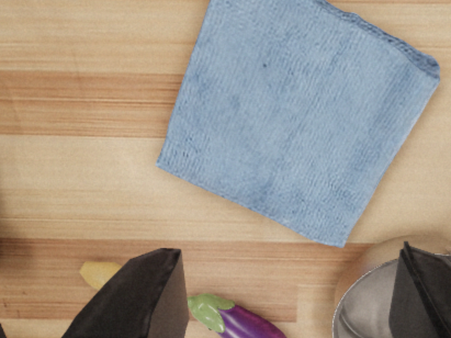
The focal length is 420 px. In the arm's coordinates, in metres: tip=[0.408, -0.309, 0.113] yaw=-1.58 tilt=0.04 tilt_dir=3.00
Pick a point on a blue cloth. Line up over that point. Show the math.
Blue cloth: pixel (352, 90)
Going straight down, the gripper lands at: (287, 141)
Error right in the image ~ 0.030 m
Error up in the image ~ 0.024 m
Image right, in the arm's axes = (cos(yaw), sin(yaw)) = (cos(-1.58), sin(-1.58)) = (-0.009, -1.000)
Image up, in the arm's axes = (-sin(yaw), cos(yaw)) = (1.000, -0.009)
Move = error right * image right + error up * image up = 0.030 * (-0.009, -1.000) + 0.024 * (1.000, -0.009) = (0.024, -0.030) m
Goal = tip + move = (0.408, -0.309) + (0.024, -0.030) = (0.432, -0.339) m
Length of the move = sqrt(0.024**2 + (-0.030)**2) = 0.038 m
Lined up before the move (within 0.02 m)? 0.038 >= 0.02, so no
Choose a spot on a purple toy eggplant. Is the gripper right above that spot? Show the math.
Purple toy eggplant: pixel (225, 317)
Going straight down, the gripper lands at: (287, 141)
Error right in the image ~ -0.038 m
Error up in the image ~ -0.107 m
Image right, in the arm's axes = (cos(yaw), sin(yaw)) = (cos(-1.58), sin(-1.58)) = (-0.009, -1.000)
Image up, in the arm's axes = (-sin(yaw), cos(yaw)) = (1.000, -0.009)
Move = error right * image right + error up * image up = -0.038 * (-0.009, -1.000) + (-0.107) * (1.000, -0.009) = (-0.107, 0.039) m
Goal = tip + move = (0.408, -0.309) + (-0.107, 0.039) = (0.301, -0.270) m
Length of the move = sqrt((-0.107)**2 + 0.039**2) = 0.114 m
Lined up (within 0.02 m)? 0.114 >= 0.02, so no
